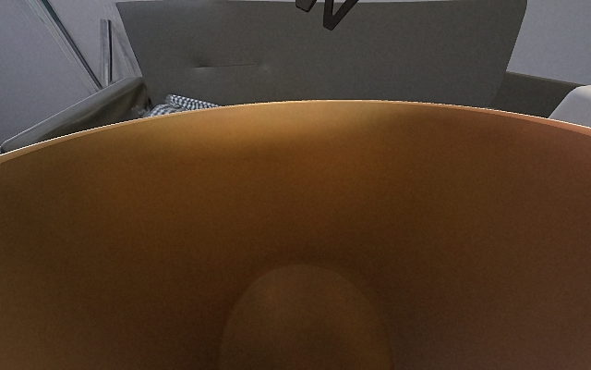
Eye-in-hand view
deeper of point 401,141 and point 346,276: point 346,276
depth to point 500,218 (cm): 3.7
farther from camera (point 373,252 vs point 140,204): point 373,252
point 292,130 range from camera (cm): 8.2
depth reading for point 328,290 (cm): 9.9
Euclidean distance point 373,252 to point 346,276 (cm): 2.7
